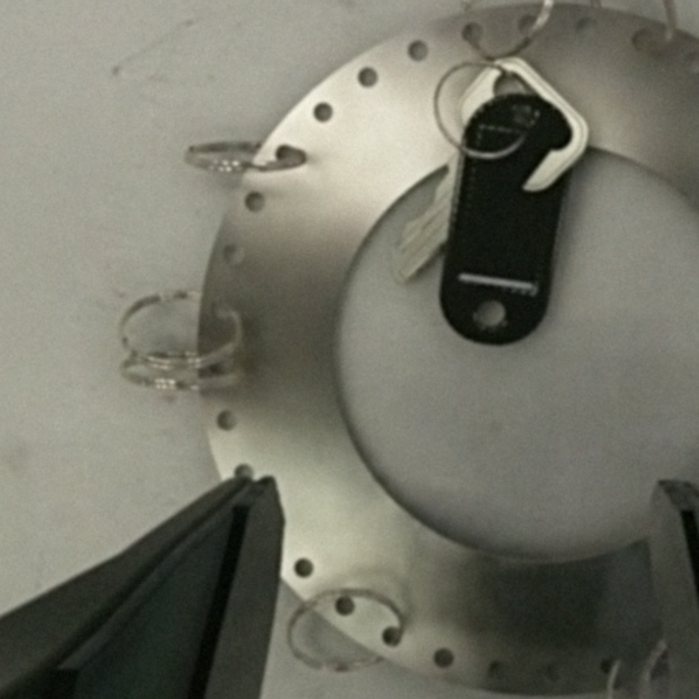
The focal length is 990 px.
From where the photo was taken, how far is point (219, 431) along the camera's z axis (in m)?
0.207

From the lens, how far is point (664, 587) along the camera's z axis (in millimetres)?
137

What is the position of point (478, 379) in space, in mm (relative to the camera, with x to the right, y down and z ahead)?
(27, 6, 204)

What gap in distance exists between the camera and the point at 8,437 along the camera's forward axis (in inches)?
8.49

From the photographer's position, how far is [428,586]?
0.204m

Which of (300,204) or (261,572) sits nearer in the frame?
(261,572)

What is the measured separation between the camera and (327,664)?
0.209 meters

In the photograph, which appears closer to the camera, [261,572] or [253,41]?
[261,572]

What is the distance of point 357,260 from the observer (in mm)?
205

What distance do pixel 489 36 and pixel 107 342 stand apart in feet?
0.329

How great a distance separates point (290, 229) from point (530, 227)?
0.158 feet

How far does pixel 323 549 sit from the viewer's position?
0.676 ft

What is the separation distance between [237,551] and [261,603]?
15 mm

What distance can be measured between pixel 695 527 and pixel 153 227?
0.423ft

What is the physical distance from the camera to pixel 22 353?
0.214 m

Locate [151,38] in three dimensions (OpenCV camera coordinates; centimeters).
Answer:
(-4.0, -6.4, 20.6)
